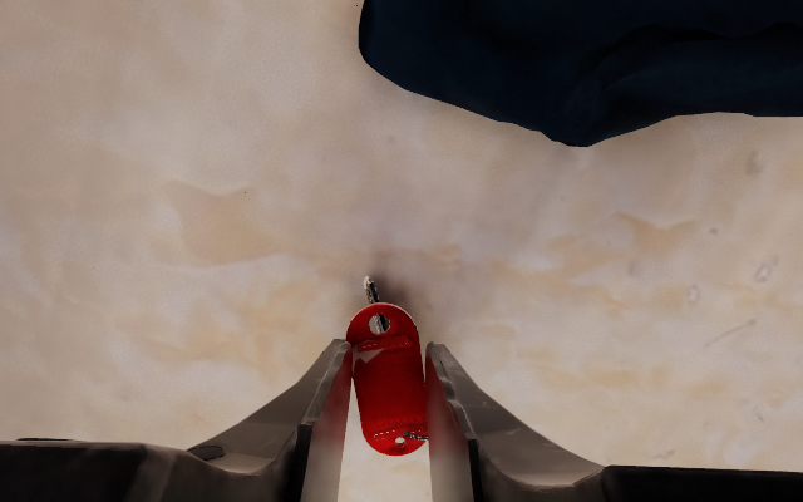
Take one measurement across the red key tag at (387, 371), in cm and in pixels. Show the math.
Real size ≈ 4.9 cm
Edge pixels: (375, 302), (403, 455)
Apparent size = √((403 - 375)² + (455 - 302)²) = 156 px
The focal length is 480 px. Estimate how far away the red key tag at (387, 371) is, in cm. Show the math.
Distance from the camera = focal length × real size / apparent size = 480 × 4.9 / 156 = 15.1 cm
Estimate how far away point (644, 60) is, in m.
0.106
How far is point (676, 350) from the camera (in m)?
0.177
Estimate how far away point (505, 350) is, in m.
0.178
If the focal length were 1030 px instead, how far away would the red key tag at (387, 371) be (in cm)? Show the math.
Distance from the camera = focal length × real size / apparent size = 1030 × 4.9 / 156 = 32.4 cm
